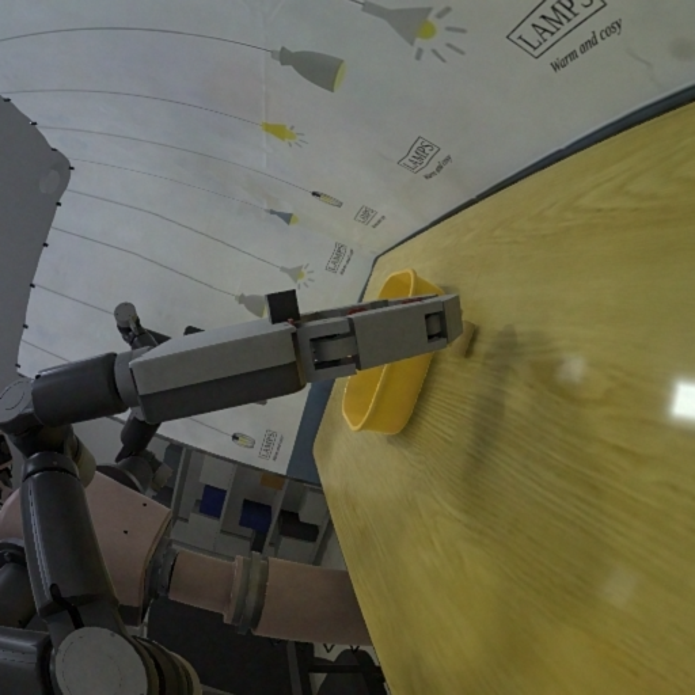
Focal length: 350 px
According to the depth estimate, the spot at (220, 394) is 20.5 cm from the camera.
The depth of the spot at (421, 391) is 47.4 cm.
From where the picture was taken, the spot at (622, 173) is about 20.8 cm away.
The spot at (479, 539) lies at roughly 25.9 cm from the camera.
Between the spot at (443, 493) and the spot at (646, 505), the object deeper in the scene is the spot at (443, 493).
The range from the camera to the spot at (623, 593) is 12.0 cm.
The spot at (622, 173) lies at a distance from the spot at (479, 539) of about 33.7 cm.
